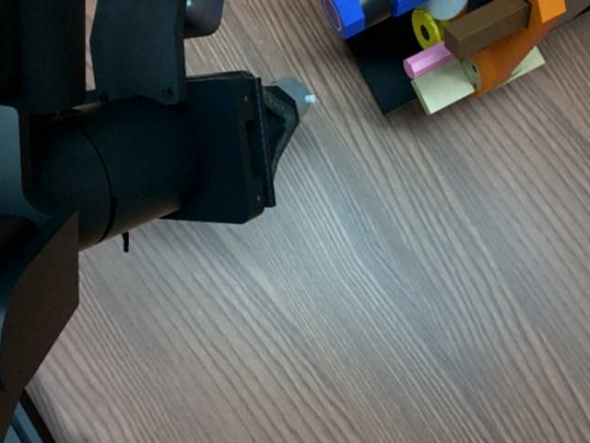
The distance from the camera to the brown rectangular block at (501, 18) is 32 cm.
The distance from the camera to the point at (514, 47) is 35 cm.
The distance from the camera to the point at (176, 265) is 48 cm.
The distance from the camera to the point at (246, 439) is 47 cm.
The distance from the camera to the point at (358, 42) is 49 cm.
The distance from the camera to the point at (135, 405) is 47 cm.
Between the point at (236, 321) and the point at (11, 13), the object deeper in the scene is the point at (236, 321).
